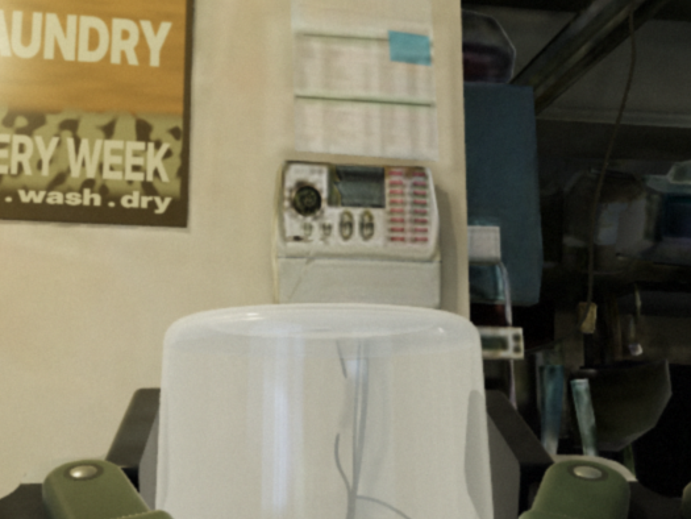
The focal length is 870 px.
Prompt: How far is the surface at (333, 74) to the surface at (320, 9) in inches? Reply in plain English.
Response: About 3.2 inches apart.

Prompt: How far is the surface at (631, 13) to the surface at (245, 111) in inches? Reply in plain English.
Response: About 26.0 inches apart.

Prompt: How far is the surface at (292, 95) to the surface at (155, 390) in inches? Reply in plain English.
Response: About 34.2 inches apart.

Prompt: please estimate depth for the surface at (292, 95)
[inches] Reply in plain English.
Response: Approximately 39.5 inches.

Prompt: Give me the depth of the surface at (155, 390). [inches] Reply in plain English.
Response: Its depth is about 6.4 inches.

